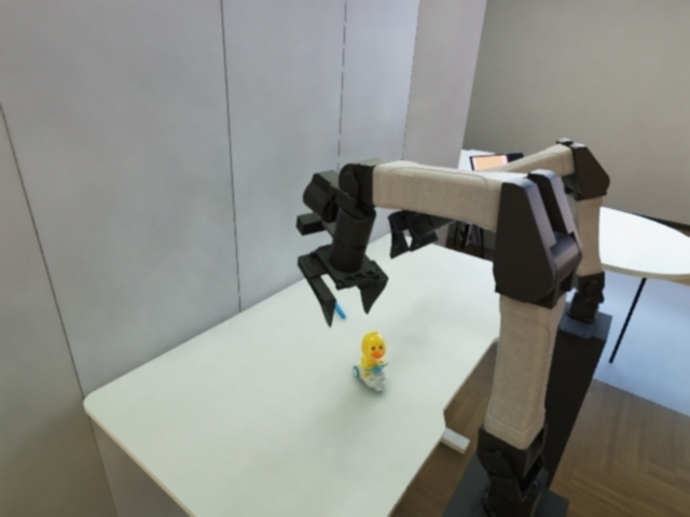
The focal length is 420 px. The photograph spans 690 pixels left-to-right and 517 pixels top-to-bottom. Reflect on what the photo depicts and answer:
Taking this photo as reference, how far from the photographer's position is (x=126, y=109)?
0.74 metres

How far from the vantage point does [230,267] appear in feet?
3.43

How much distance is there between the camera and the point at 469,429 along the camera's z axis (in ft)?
5.81

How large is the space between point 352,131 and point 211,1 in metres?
0.56

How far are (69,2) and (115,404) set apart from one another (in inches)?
27.10

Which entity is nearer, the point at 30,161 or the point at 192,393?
the point at 30,161

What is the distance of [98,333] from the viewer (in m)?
0.82

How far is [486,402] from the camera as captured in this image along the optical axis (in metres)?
1.92

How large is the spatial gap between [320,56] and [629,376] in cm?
213.8

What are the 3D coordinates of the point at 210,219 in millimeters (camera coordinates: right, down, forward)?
(-303, -89, 954)

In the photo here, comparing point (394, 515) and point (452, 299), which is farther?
point (394, 515)

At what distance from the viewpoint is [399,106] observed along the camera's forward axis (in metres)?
1.47

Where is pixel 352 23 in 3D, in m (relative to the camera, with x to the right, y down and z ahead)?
(0.019, -0.634, 1.135)

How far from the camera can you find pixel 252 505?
0.65 metres

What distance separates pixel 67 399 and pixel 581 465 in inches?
68.96

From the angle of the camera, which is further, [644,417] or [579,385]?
[644,417]

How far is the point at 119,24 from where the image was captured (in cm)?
68.6

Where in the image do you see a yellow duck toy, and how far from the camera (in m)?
[373, 343], 0.851 m
